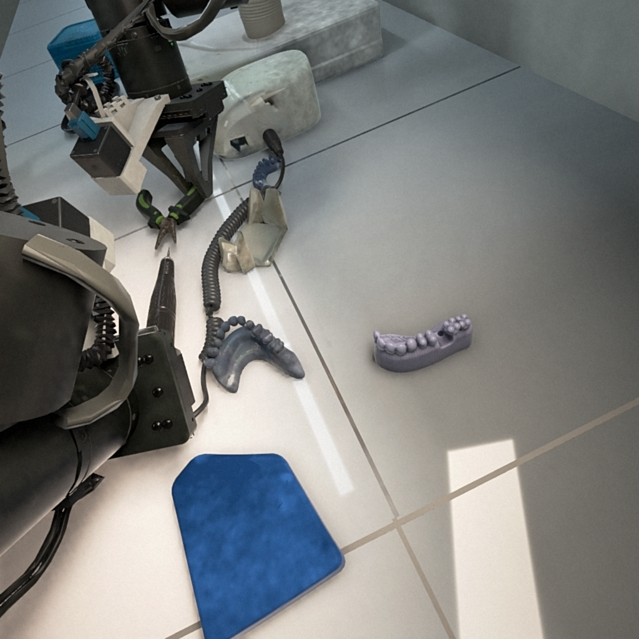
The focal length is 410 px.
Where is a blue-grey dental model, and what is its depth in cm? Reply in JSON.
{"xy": [268, 351], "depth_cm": 30.1}
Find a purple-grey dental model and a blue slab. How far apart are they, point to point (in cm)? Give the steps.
Purple-grey dental model: pixel (412, 350), depth ≈ 26.6 cm
Blue slab: pixel (276, 533), depth ≈ 23.2 cm
Difference across the image ≈ 13.1 cm
Depth difference = 26.6 - 23.2 = 3.4 cm
Distance = √(difference across the image² + depth difference²) = √(13.1² + 3.4²) = 13.5 cm
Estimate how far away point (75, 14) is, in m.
1.110
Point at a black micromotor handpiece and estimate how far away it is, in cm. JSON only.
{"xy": [161, 308], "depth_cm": 34.3}
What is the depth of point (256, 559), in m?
0.226
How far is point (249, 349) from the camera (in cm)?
31.2
